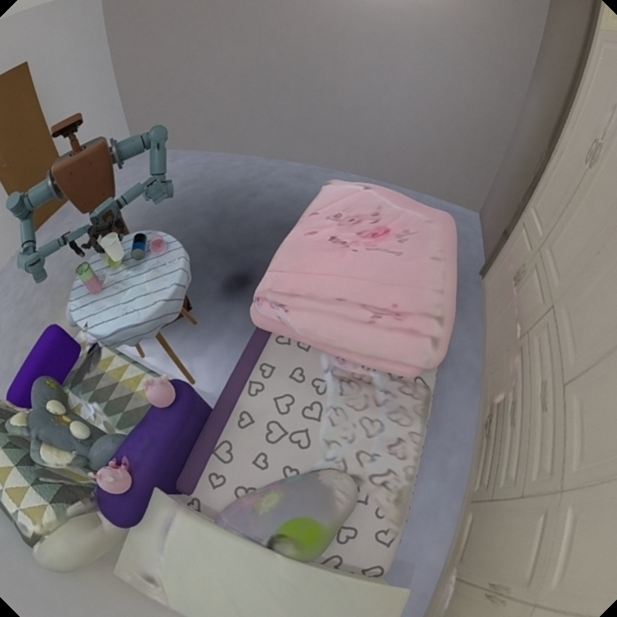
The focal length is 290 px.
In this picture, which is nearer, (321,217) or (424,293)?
(424,293)

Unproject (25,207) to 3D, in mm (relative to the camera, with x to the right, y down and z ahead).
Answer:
(-1321, -470, 847)

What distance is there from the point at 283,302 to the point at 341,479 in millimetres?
762

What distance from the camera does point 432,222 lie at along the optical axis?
4.988ft

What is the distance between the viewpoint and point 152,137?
3.429ft

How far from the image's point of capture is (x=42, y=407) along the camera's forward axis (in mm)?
848

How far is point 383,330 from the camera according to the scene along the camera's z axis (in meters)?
1.209

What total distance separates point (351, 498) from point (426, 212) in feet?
5.059

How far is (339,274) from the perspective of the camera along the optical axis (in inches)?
52.61

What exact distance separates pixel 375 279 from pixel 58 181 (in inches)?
60.65

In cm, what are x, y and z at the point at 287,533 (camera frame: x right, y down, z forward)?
(-7.1, 74.0, 76.4)

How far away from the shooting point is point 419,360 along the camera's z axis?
1.130 meters

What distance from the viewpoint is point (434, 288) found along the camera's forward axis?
1252mm

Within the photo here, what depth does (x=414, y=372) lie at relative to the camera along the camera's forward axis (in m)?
1.211

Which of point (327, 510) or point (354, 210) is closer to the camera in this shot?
point (327, 510)

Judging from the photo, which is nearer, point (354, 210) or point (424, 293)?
point (424, 293)

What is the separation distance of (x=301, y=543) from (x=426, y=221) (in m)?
1.641
